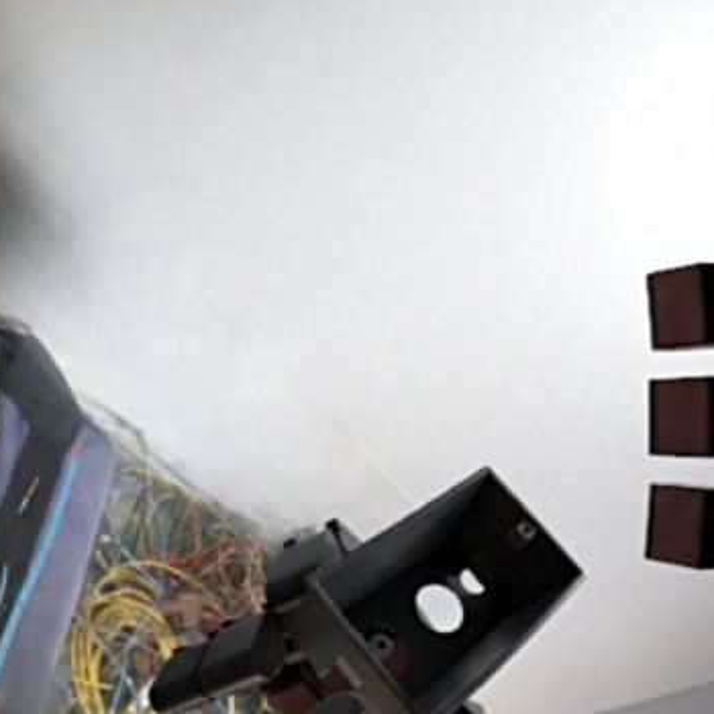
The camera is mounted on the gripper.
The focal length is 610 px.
I need to know: is the black outlet box at pixel (x=429, y=680) over 0.14 m from the camera? Reply YES or NO.
=> YES.
Order the spot at (x=74, y=566) and the spot at (x=33, y=606) by distance to the camera: which is closest?
=> Pretty sure it's the spot at (x=33, y=606).
How much deeper does the spot at (x=29, y=641) sit in the image than the spot at (x=476, y=535)?
=> Around 0.076 m, I think.
How far does the camera sit from the spot at (x=376, y=684)?
=> I'd say 0.169 m.
Distance from the spot at (x=47, y=370) to the black outlet box at pixel (x=429, y=680)?
=> Estimated: 0.360 m.
What's the distance to the spot at (x=47, y=370) from the camera position?
=> Roughly 0.423 m.
